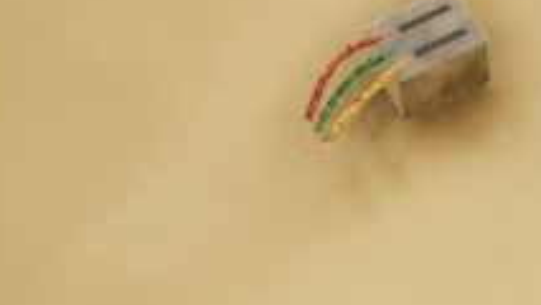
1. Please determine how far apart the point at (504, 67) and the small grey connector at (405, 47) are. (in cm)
1.7 centimeters.
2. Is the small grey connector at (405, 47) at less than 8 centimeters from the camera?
No.
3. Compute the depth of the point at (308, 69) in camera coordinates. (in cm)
21.5 centimeters.
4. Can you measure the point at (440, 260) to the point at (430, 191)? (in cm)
1.1 centimeters.
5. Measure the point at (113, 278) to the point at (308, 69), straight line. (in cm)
4.2 centimeters.
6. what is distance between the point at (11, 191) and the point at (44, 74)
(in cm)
2.0 centimeters.
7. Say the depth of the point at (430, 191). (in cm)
20.1 centimeters.
